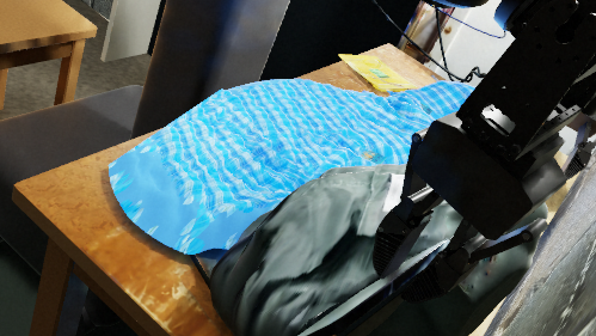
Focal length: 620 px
(1) What's the distance to the yellow rectangular panel located at (383, 81) from the camera position? I need it in meters.
Solution: Roughly 1.089m
(2) For the surface at (302, 77) and the flat black slab located at (323, 330), how much farther from the camera is the first? I need it in meters.
Solution: Roughly 0.588m
(3) Of the surface at (178, 124) and the surface at (462, 289), which lies nearer to the camera?
Solution: The surface at (462, 289)
(4) Pick the farther one: the surface at (380, 42) or the surface at (319, 291).
Solution: The surface at (380, 42)
(5) Measured from the camera, is the surface at (122, 252) farther than the surface at (558, 313)? Return a boolean.
Solution: True
(6) Estimate the true distance between the yellow rectangular panel located at (383, 81) and the flat black slab located at (323, 330). I need it in meters.
Solution: Roughly 0.731m
(7) Find the distance between the surface at (319, 291) and the surface at (380, 42). I need it in meters.
Solution: Roughly 1.269m
